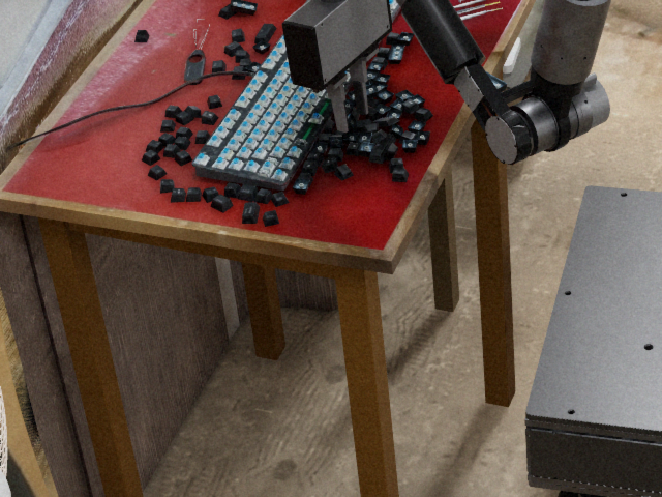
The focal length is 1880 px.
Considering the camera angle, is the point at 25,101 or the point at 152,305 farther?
the point at 152,305

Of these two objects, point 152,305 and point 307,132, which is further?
point 152,305

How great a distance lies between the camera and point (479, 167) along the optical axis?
276.4cm

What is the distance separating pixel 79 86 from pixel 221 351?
827 mm

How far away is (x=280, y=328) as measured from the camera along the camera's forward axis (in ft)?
10.462

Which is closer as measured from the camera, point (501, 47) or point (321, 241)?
point (321, 241)

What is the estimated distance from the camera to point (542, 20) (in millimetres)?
1958

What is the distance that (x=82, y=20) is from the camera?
2.551m

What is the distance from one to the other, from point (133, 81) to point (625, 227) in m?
0.778

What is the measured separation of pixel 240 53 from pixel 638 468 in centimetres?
76.8

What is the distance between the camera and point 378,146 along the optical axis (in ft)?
7.634

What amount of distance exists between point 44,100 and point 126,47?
154 millimetres

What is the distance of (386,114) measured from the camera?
7.828 ft

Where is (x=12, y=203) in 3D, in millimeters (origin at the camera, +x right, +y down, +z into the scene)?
(-393, -56, 2328)

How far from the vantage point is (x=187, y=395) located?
3103 mm

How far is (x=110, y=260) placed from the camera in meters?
2.747

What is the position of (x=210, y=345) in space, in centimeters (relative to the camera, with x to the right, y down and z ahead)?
(-20.2, 16.2, 315.9)
